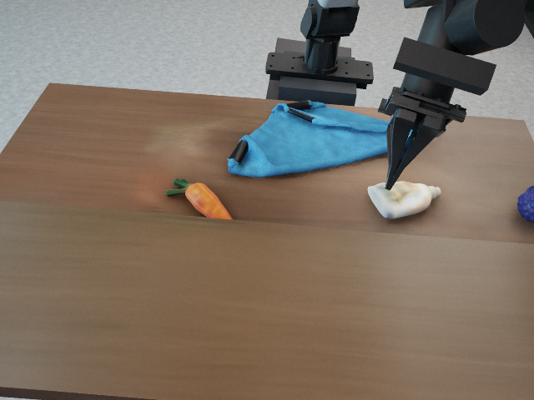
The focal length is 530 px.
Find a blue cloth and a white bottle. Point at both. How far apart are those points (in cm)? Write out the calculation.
Blue cloth: pixel (329, 132), depth ≈ 83.7 cm
White bottle: pixel (414, 195), depth ≈ 71.9 cm
Difference across the image ≈ 14.2 cm
Depth difference = 83.7 - 71.9 = 11.8 cm
Distance = √(difference across the image² + depth difference²) = √(14.2² + 11.8²) = 18.5 cm
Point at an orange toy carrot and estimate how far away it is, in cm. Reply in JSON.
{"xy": [198, 192], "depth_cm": 69.6}
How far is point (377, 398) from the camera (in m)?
0.40
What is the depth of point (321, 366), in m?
0.41
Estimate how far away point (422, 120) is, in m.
0.58
